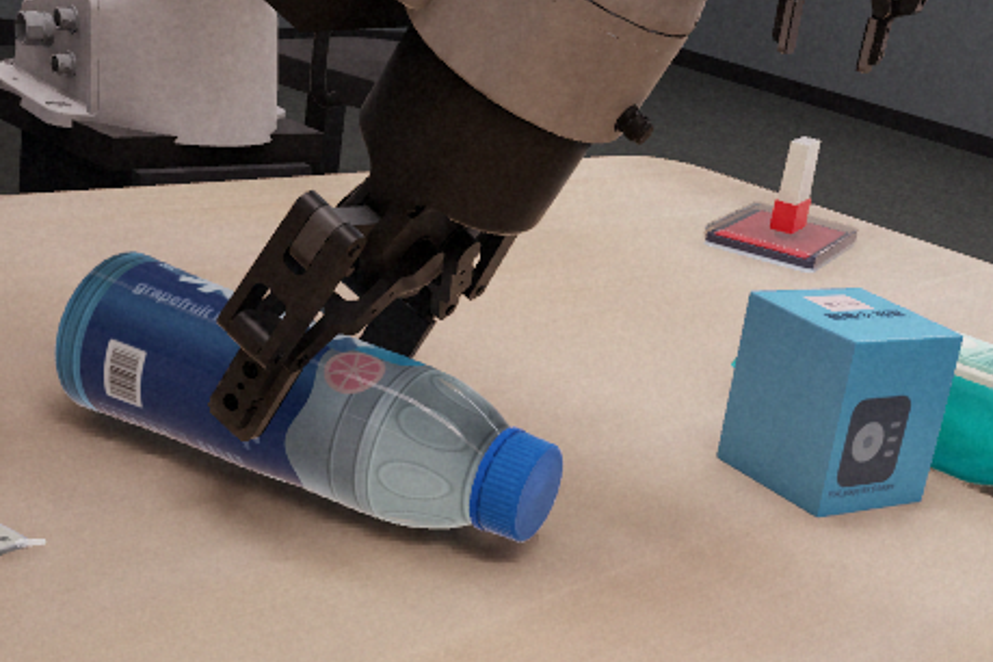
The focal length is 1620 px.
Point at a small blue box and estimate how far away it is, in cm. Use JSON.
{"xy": [853, 435], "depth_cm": 70.2}
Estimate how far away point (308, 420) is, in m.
0.603
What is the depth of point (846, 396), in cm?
68.9
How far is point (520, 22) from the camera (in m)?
0.514
